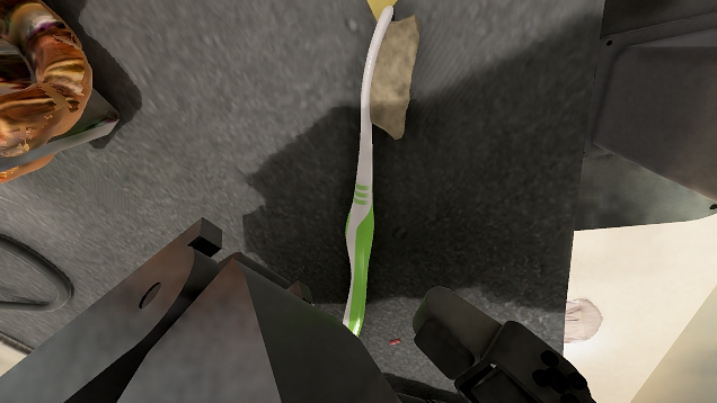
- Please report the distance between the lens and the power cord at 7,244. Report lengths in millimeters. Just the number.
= 164
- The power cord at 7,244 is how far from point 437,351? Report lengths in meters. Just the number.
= 0.272
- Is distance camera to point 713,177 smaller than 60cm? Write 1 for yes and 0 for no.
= 1
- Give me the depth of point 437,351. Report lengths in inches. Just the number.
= 3.4
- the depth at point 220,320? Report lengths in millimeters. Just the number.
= 21
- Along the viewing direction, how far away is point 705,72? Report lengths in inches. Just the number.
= 9.7
